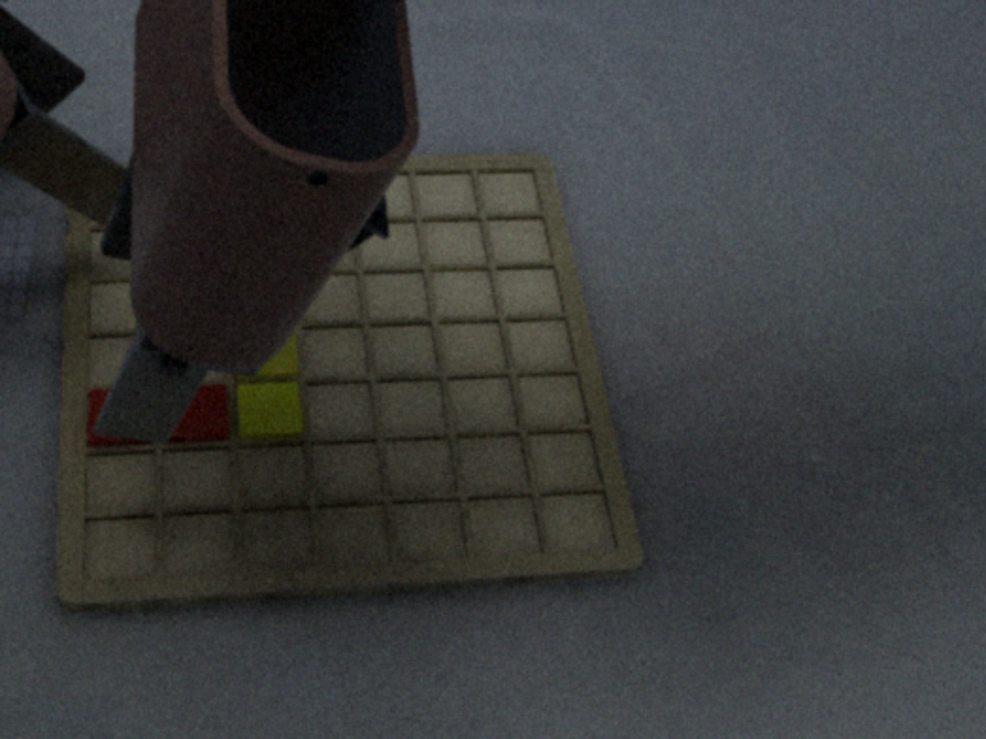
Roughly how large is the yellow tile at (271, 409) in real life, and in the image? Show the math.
Real size ≈ 2.5 cm
Edges: (237, 412), (299, 408)
Apparent size = √((299 - 237)² + (412 - 408)²) = 62 px
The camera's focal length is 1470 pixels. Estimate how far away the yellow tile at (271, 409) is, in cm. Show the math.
Distance = focal length × real size / apparent size = 1470 × 2.5 / 62 = 59.3 cm
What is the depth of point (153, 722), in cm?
52.7
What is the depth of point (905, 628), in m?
0.571
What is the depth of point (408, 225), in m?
0.669
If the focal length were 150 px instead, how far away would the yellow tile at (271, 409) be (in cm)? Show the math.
Distance = focal length × real size / apparent size = 150 × 2.5 / 62 = 6.0 cm
